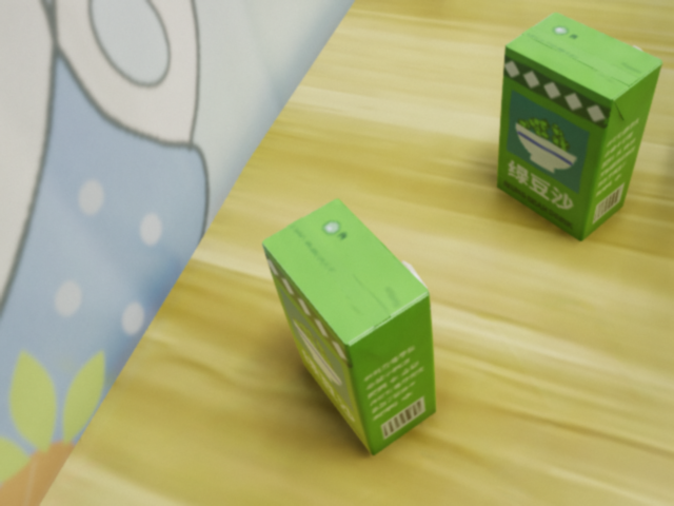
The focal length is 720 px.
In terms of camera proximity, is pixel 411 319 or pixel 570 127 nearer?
pixel 411 319

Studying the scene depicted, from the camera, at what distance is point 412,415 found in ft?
1.087

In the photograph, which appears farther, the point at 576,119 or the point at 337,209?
the point at 576,119

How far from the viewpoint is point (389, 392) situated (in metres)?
0.301

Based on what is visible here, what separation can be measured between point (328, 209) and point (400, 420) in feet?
0.339

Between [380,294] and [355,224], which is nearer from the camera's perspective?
[380,294]

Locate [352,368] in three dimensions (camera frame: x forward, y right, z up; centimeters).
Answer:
(27.1, 0.6, -4.4)

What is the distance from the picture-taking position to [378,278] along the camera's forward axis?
0.274 metres

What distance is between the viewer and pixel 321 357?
308 mm

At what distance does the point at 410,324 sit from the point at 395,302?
0.041 ft

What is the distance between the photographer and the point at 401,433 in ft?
1.109

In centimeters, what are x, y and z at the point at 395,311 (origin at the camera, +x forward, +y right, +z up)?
(26.4, 2.2, -2.2)

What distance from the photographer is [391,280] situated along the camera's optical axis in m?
0.273

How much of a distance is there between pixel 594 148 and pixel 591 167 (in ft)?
0.041

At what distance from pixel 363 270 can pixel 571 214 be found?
165 millimetres

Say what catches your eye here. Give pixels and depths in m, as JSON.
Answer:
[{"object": "green drink box", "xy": [336, 292], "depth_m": 0.272}]

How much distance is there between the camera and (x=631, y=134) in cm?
35.7

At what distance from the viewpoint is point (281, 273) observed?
0.947 ft
